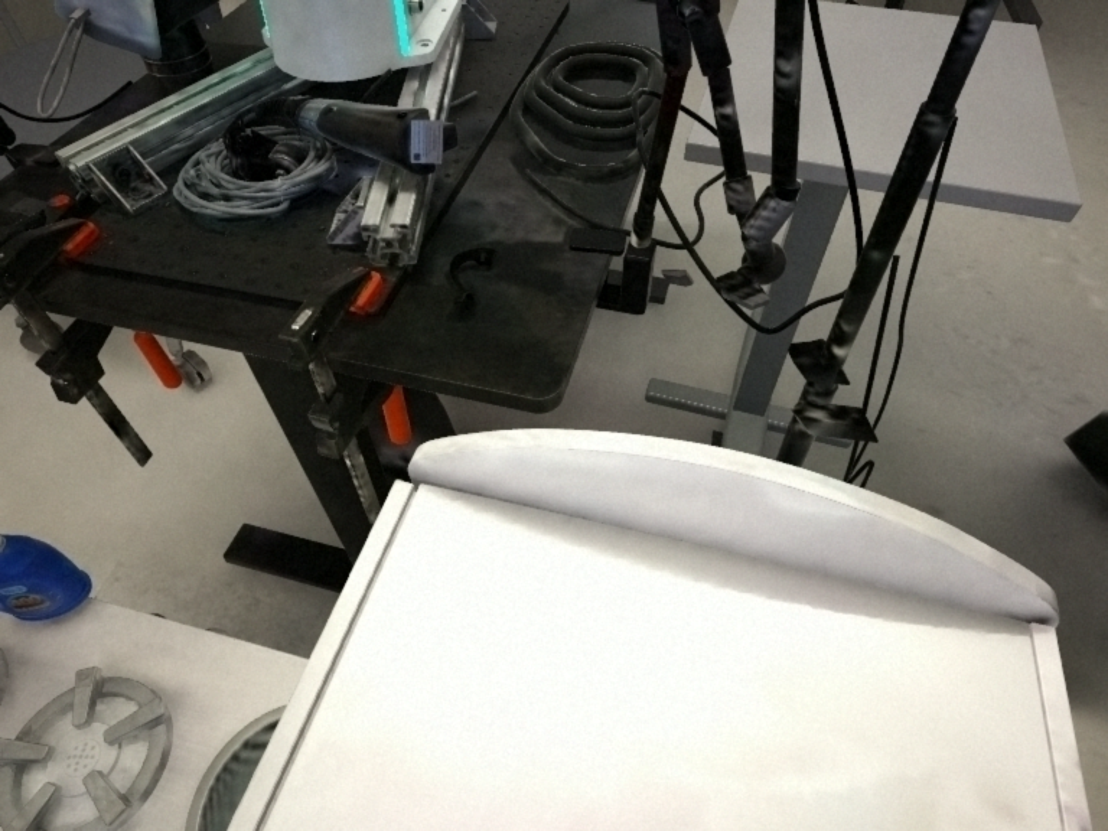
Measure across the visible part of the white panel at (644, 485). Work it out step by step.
True span ≈ 21.9 cm
Edge pixels: (431, 440), (1025, 567)
Span in the image = √((1025 − 431)² + (567 − 440)²) = 607 px
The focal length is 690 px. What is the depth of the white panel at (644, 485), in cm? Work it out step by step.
Distance from the camera = focal length × true span / span in the image = 690 × 21.9 / 607 = 24.9 cm
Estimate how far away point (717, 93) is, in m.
0.426
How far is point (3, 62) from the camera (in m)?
1.297
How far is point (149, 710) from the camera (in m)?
0.575
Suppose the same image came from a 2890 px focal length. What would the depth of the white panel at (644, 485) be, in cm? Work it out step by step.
Distance from the camera = focal length × true span / span in the image = 2890 × 21.9 / 607 = 104.3 cm
